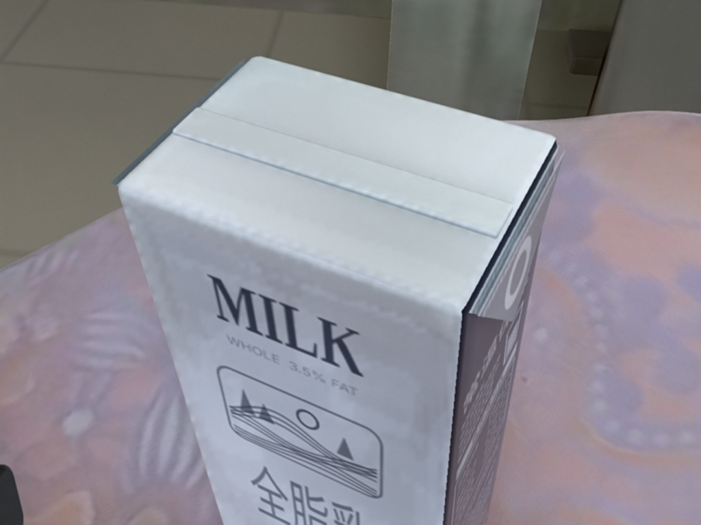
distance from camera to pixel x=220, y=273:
0.117m
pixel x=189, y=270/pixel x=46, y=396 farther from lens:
pixel x=46, y=396
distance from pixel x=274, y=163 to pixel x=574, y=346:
0.179m
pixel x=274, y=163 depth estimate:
0.116m
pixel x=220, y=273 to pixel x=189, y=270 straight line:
0.007m
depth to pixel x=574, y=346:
0.267m
